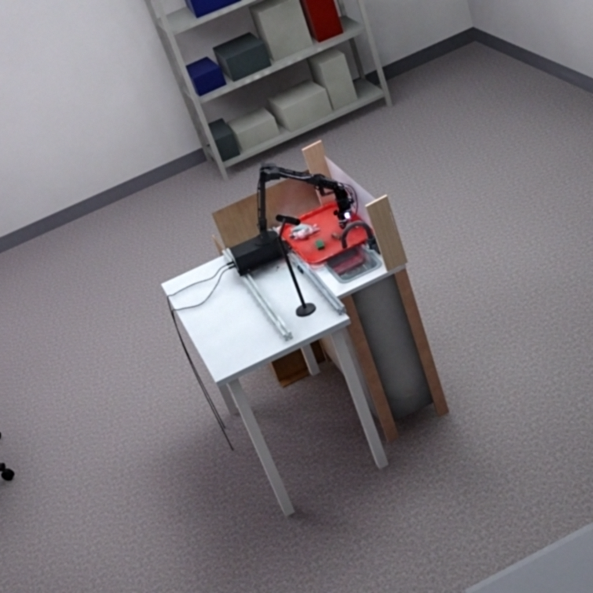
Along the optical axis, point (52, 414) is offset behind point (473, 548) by 153 cm.
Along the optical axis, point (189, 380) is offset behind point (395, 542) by 128 cm.
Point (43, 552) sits 445 cm from the camera.
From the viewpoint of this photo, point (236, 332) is 402 cm away.
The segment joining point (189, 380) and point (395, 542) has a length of 163 cm.
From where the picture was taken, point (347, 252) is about 431 cm away.
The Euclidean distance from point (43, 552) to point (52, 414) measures 98 cm.
